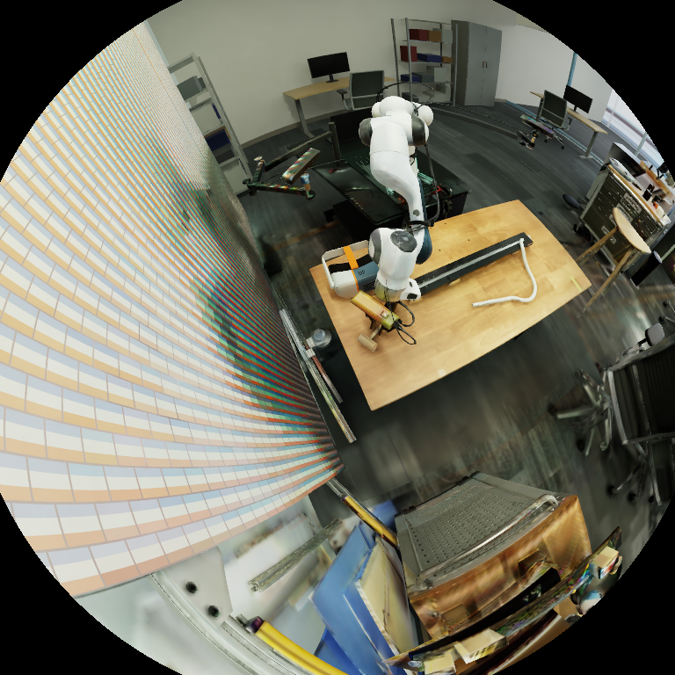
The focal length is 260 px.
Looking at the stool at (593,299) and the chair at (622,372), the one further back is the stool.
The point at (395,303) has a depth from the camera of 69.8 centimetres.
Along the camera's viewing axis, the white rope at (490,301) is 81.3 centimetres out.
The distance of the white rope at (490,301) from the long black beam at (485,256) is about 19.3 centimetres.
Depth-wise, of the long black beam at (485,256) and the point at (74,296), the nearer is the point at (74,296).
Measured in 3D, the distance from the stool at (593,299) to the chair at (622,372) is 75.1 centimetres.
